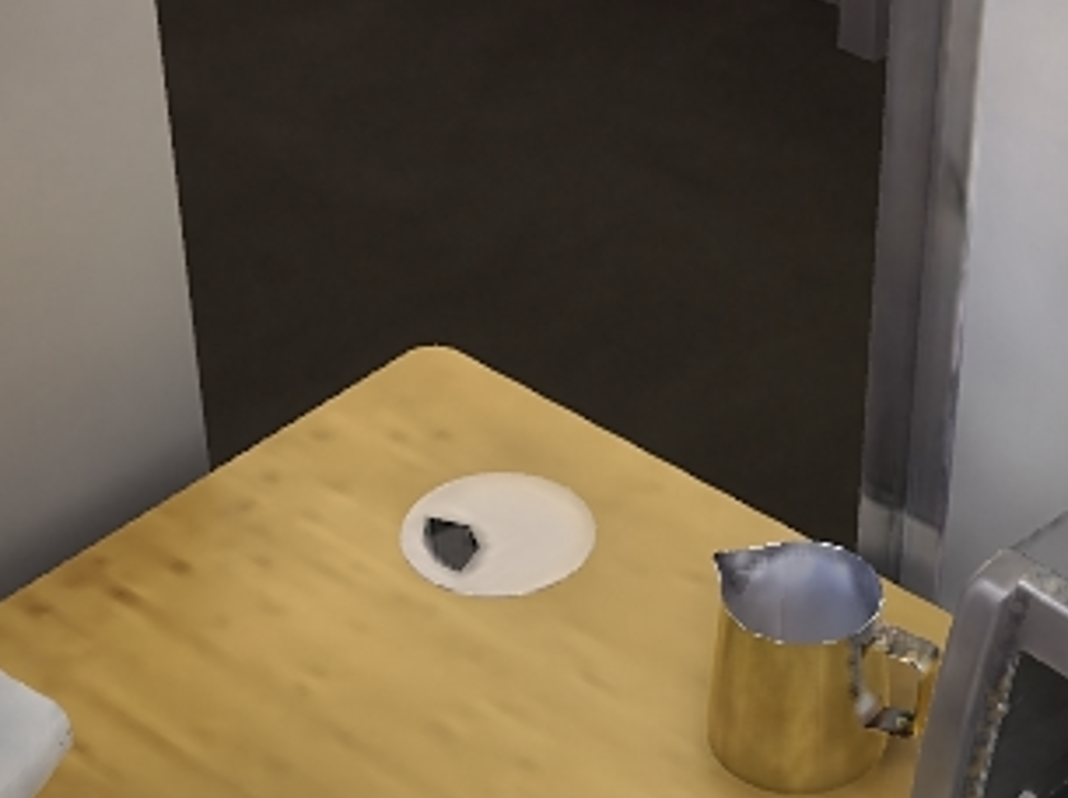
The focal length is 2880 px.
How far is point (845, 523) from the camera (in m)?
2.560
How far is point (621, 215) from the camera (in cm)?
293.5
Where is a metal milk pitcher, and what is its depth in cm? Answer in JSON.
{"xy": [810, 722], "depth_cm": 122.1}
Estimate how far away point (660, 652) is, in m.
1.311
